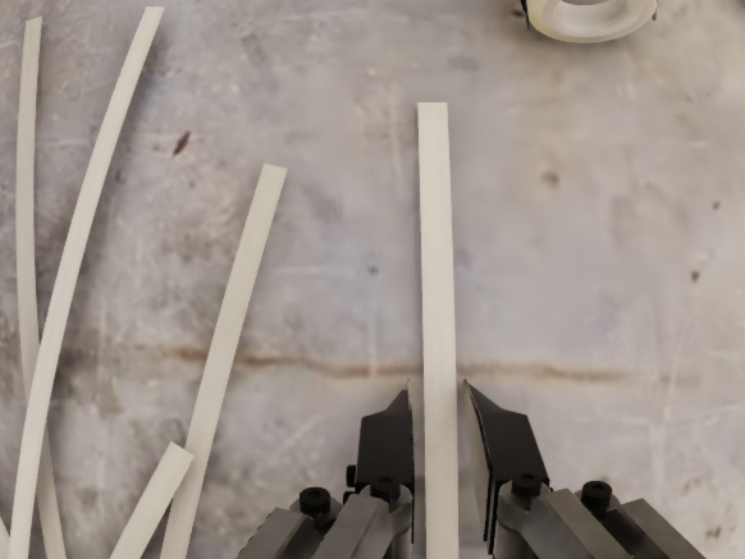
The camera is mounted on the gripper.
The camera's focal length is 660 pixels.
Query: Measure the sideways offset of the spot at <18, 241> from the jaws. Report lengths in inches. Round it. Use signs: + is left.
Result: 5
Query: Q: how far are the fingertips from the spot at <443, 147> (inches)? Round it.
Result: 3
